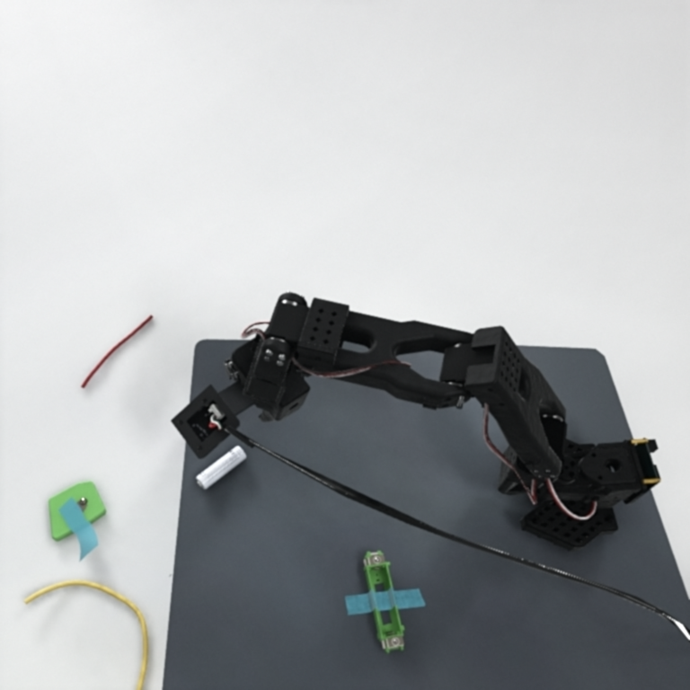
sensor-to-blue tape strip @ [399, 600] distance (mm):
661
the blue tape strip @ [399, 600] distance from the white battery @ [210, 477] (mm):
205
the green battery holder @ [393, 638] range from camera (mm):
632
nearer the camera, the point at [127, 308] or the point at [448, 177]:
point at [127, 308]
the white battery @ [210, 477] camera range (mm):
690
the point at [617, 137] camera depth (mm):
979
